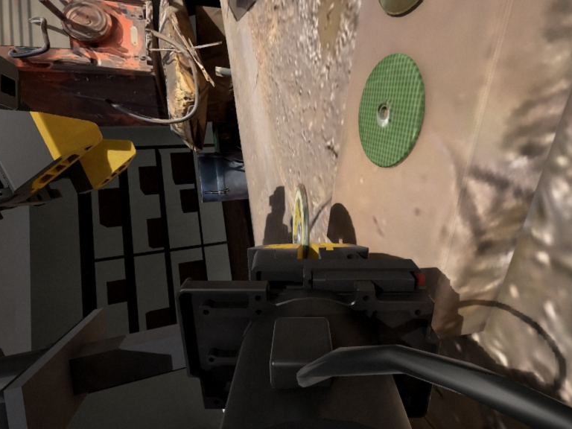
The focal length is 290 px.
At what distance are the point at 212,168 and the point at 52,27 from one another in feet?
2.413

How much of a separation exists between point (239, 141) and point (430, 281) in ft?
5.726

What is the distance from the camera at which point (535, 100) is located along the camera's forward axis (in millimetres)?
139

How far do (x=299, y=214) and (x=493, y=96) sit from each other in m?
0.152

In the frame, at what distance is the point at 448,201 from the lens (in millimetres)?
159

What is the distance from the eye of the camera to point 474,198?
155mm

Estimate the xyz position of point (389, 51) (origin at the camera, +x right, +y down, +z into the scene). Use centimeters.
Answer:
(7.2, -11.2, 19.4)

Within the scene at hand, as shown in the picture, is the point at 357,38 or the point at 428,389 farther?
the point at 357,38

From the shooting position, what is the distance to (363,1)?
0.714 feet

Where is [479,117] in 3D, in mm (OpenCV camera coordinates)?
(96, -48, 137)

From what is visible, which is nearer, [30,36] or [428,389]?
[428,389]

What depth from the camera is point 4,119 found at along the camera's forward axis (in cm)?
20.8

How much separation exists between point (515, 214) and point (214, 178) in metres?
1.408

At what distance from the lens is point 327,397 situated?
6.8 cm

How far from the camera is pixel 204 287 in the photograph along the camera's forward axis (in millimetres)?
108

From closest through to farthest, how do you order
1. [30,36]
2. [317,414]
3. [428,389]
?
[317,414], [428,389], [30,36]

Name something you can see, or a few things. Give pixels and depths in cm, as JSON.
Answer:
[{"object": "green grinding disc", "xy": [382, 93], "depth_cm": 20.1}, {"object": "yellow grinding disc", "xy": [299, 211], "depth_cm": 24.2}]

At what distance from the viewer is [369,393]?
0.236 feet
